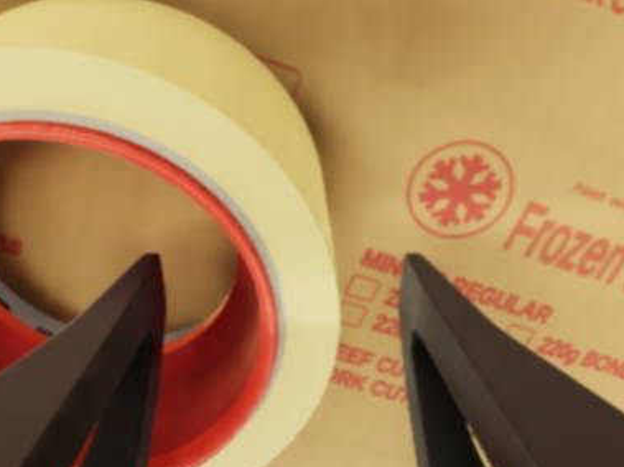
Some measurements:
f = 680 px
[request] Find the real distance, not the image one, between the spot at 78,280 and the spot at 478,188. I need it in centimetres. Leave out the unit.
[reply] 10.2
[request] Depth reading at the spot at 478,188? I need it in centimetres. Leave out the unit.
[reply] 16.4
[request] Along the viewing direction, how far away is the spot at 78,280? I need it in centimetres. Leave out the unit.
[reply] 17.1
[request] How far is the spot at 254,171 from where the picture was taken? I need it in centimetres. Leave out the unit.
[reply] 10.7
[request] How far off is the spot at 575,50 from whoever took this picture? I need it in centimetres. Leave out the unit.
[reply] 15.0
